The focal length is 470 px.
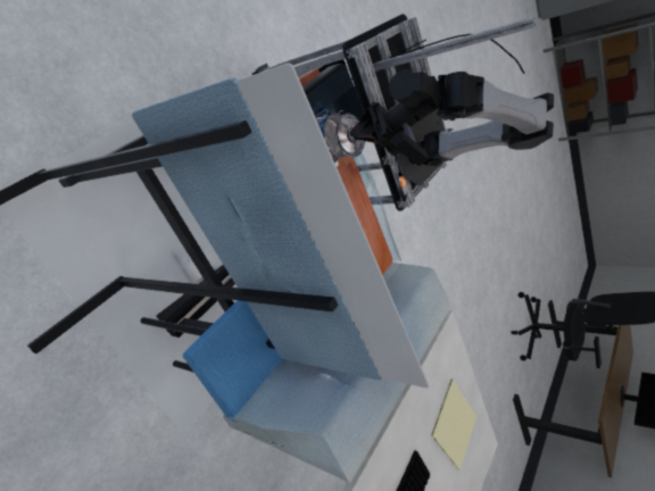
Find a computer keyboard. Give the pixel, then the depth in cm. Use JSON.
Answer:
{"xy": [414, 467], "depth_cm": 140.5}

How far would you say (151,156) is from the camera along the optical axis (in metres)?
0.927

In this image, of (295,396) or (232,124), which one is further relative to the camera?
(295,396)

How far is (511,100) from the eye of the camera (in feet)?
3.000

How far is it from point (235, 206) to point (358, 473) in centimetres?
79.4

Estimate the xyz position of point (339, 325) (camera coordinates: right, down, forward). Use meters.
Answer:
(0.025, 0.166, 0.969)

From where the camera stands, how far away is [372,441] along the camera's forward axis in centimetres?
112.5

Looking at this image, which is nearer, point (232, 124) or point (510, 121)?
point (232, 124)

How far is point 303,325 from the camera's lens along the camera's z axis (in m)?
1.052

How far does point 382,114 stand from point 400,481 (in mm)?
1054

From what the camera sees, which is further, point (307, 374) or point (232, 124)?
point (307, 374)

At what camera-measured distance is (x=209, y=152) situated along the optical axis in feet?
2.807

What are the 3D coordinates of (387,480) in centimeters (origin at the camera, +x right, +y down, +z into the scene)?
(17.0, 66.6, 132.3)

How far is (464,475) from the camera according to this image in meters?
1.707

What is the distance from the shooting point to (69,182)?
1.330 m

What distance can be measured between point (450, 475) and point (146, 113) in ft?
4.908

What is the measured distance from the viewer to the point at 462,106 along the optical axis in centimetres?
86.3

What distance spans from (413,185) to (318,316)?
57.5cm

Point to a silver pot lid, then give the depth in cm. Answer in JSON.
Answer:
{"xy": [355, 149], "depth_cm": 107.0}
